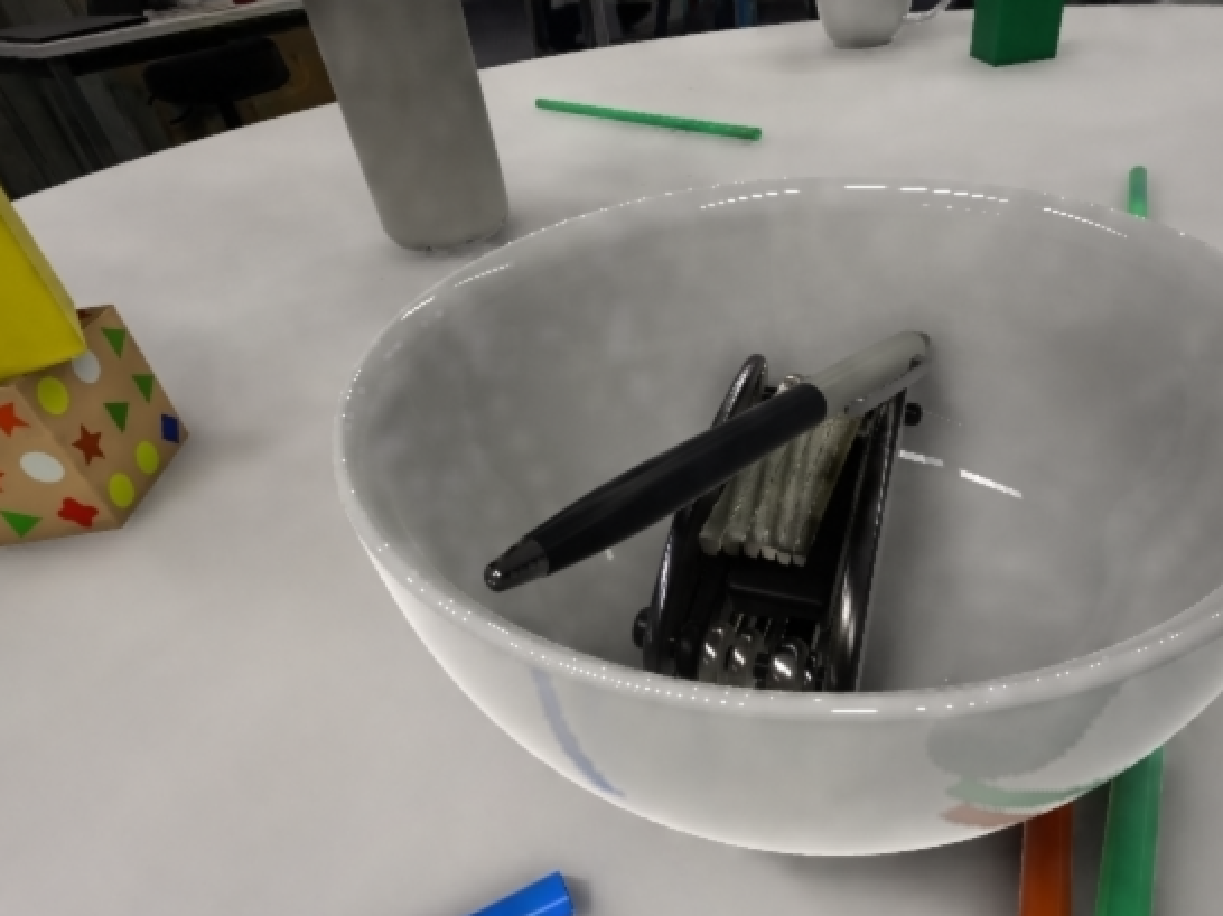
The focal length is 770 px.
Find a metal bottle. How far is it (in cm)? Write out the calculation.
Pixel: (361, 23)
Endpoints: (336, 94), (472, 55)
Size in the image = √((472 - 336)² + (94 - 55)²) = 141 px
Actual size ≈ 6.7 cm
Distance = focal length · actual size / size in the image = 770 · 6.7 / 141 = 36.6 cm
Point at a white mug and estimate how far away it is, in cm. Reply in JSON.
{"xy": [867, 14], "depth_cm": 68.6}
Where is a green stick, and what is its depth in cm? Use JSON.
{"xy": [713, 126], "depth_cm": 53.0}
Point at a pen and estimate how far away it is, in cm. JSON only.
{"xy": [742, 449], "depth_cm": 12.5}
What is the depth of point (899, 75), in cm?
61.6
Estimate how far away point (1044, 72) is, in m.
0.570
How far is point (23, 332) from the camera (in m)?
0.213
